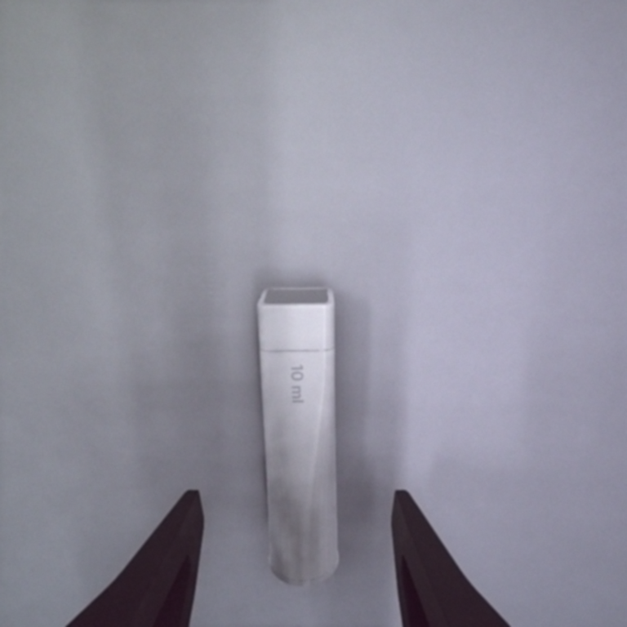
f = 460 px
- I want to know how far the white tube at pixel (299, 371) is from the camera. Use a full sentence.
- From the viewpoint of this photo, the white tube at pixel (299, 371) is 120 mm away.
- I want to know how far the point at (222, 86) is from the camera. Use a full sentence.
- From the viewpoint of this photo, the point at (222, 86) is 119 mm away.
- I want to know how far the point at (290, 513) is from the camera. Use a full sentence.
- From the viewpoint of this photo, the point at (290, 513) is 133 mm away.
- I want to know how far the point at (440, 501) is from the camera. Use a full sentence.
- From the viewpoint of this photo, the point at (440, 501) is 157 mm away.
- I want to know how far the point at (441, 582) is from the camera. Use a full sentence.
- From the viewpoint of this photo, the point at (441, 582) is 88 mm away.
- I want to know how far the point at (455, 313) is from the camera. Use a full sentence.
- From the viewpoint of this photo, the point at (455, 313) is 137 mm away.
